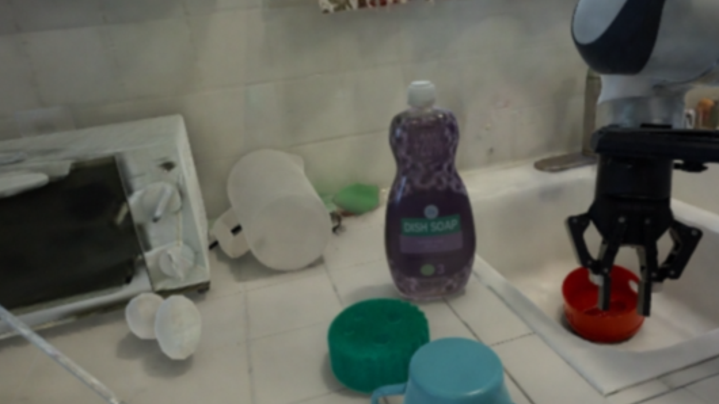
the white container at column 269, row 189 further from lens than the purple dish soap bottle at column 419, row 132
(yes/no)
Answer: Yes.
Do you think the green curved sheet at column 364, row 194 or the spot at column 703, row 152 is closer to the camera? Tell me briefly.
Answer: Closer: the spot at column 703, row 152
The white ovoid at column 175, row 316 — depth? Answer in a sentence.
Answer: It's roughly 48cm from the lens.
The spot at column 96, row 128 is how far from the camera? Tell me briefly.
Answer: Around 71cm.
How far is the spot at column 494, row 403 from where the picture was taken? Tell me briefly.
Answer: About 34cm from the camera.
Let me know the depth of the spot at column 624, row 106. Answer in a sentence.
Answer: The camera is 51cm from the spot at column 624, row 106.
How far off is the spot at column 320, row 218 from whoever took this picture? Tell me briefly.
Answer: Maybe 65cm.
